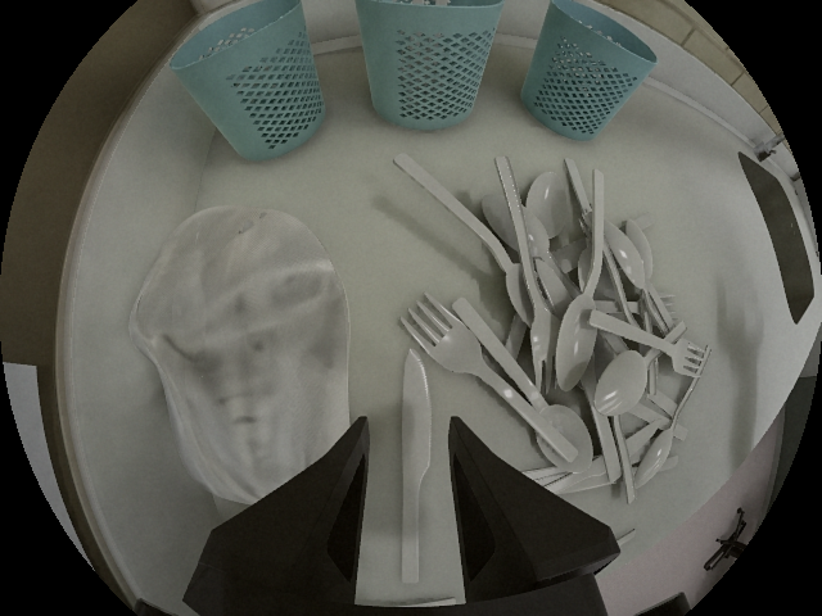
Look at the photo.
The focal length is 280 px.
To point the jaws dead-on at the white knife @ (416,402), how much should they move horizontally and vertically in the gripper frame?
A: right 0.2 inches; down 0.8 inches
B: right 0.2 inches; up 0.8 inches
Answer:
A
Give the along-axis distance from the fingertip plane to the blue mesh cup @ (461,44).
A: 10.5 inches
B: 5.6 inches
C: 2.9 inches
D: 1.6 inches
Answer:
C
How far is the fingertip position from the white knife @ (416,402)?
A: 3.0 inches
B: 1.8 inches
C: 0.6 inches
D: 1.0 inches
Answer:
B
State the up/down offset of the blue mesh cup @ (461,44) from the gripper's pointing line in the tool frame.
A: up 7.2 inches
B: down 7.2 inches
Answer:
A
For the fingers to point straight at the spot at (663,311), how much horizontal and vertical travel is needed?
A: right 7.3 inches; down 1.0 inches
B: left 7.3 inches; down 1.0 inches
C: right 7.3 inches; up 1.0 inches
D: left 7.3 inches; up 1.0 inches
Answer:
C
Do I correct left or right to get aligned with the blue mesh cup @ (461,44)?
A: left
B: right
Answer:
B
